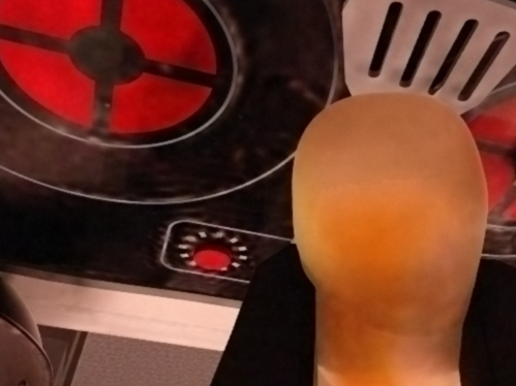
the grey spatula at (365, 29) separation from fingertips - 1.9 inches
